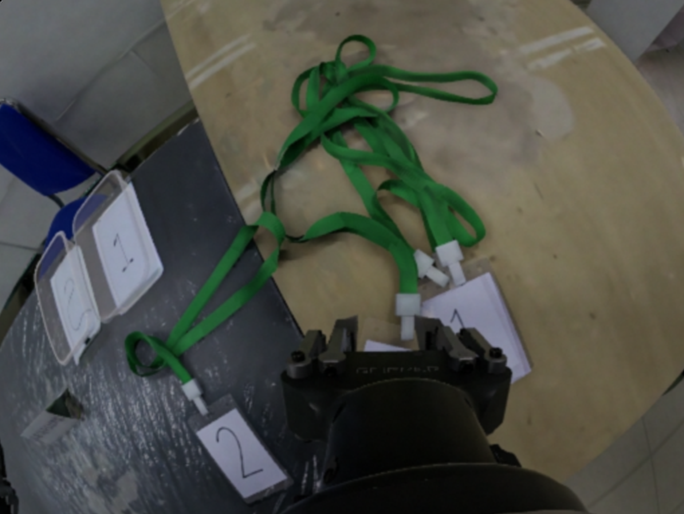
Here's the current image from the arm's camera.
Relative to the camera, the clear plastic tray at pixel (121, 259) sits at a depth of 13.7 inches.
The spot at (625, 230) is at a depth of 10.0 inches.
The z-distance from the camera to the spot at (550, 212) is 10.8 inches.
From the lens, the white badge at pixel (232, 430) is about 11.5 inches away.
